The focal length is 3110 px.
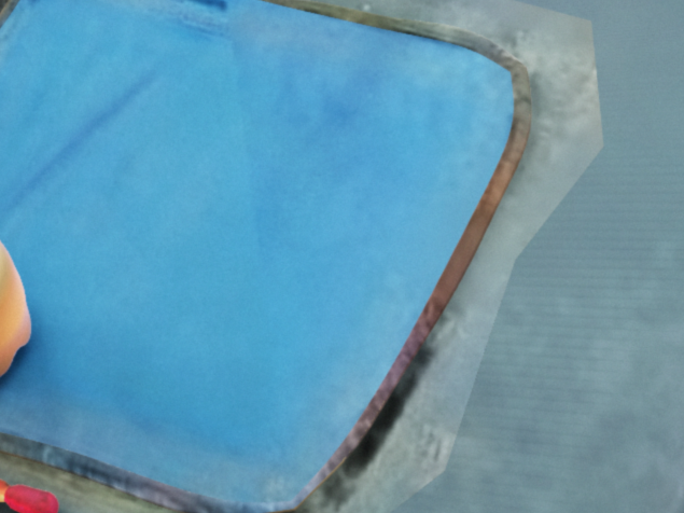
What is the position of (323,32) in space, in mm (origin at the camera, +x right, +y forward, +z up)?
(-9, 1549, 111)

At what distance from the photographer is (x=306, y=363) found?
143.8cm

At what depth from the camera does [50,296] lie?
1493mm

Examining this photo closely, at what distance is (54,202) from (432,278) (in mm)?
202

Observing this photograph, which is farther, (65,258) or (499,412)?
(65,258)

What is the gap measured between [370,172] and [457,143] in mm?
44

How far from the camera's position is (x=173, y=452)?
4.676 ft

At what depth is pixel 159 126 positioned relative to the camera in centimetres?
153.8

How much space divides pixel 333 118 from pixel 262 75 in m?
0.05

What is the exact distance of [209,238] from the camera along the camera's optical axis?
1.49 metres

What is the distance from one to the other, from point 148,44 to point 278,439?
25.2 centimetres

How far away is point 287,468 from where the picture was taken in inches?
55.42

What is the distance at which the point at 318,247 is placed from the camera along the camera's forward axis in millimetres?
1474

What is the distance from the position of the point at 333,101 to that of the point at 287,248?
0.09 metres

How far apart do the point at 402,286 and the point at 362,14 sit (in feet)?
0.55

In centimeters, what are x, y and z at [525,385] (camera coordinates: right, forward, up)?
(8.3, 140.9, -5.8)

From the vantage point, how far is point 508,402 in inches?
55.33

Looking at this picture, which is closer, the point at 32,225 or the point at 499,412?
the point at 499,412

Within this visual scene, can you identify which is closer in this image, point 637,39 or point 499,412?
point 499,412

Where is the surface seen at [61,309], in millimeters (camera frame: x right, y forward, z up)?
(-134, 1487, -25)

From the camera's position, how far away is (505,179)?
1473mm
